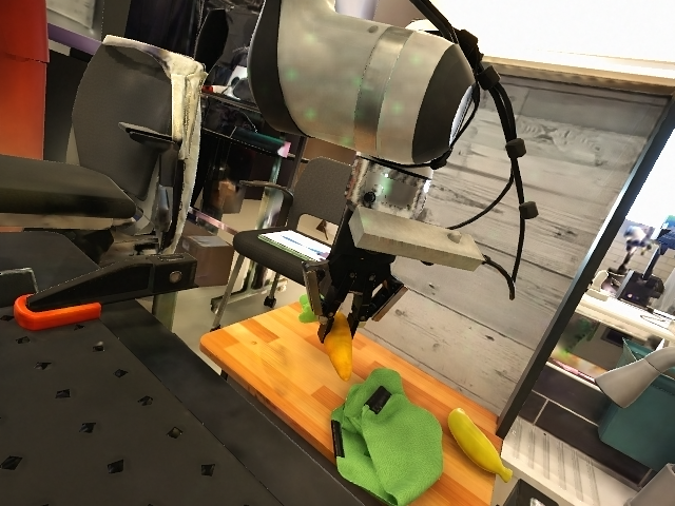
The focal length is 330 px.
Prompt: Of the two, the office chair @ (110, 183) and the tap @ (611, 383), which is closest to the camera? Use a full sentence.
Response: Of the two, the office chair @ (110, 183) and the tap @ (611, 383), the one nearest the camera is the tap.

Prompt: How far off is the yellow toy food @ (474, 438) from whoever took this picture? Use a full sentence.
Response: In this image, the depth of the yellow toy food @ (474, 438) is roughly 15.6 inches.

Prompt: Need the closer of the green towel @ (366, 431) and the surface at (149, 425) to the camera. Use a full sentence.
Response: In the comparison between the green towel @ (366, 431) and the surface at (149, 425), the closer to the camera is the surface at (149, 425).

Prompt: Is the surface at (222, 405) nearer the camera than the carrot @ (341, 361) is?
Response: yes

Prompt: Please report the distance between the lens and the surface at (235, 271). Use a full sentence.
Response: The camera is separated from the surface at (235, 271) by 51.3 inches.

Prompt: Could you figure out which of the surface at (632, 128) and the surface at (238, 101) is farther away? Use a full sentence.
Response: In this photo, of the surface at (632, 128) and the surface at (238, 101), the more distant one is the surface at (238, 101).

Prompt: please estimate depth for the surface at (73, 210)
Use a full sentence.
Response: The surface at (73, 210) appears at a camera distance of 36.8 inches.

